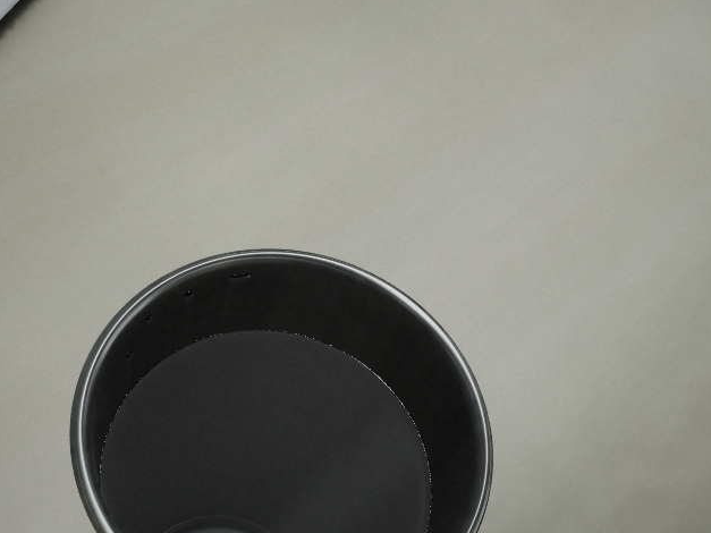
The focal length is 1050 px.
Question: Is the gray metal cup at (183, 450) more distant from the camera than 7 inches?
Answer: yes

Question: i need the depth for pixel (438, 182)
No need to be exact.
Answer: 18 inches

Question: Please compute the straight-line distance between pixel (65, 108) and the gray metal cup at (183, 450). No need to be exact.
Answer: 9 inches

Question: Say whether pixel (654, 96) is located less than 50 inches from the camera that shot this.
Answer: yes

